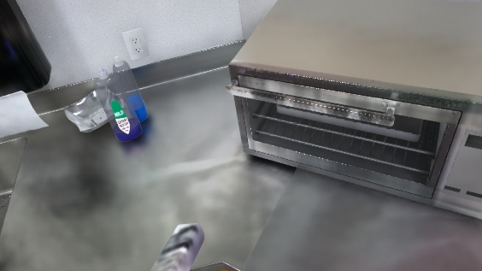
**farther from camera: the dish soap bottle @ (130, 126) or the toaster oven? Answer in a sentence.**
The dish soap bottle is further.

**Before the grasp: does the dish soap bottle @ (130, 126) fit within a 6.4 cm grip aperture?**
no

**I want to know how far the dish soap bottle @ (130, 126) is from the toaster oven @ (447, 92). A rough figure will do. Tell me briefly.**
About 83 cm apart.

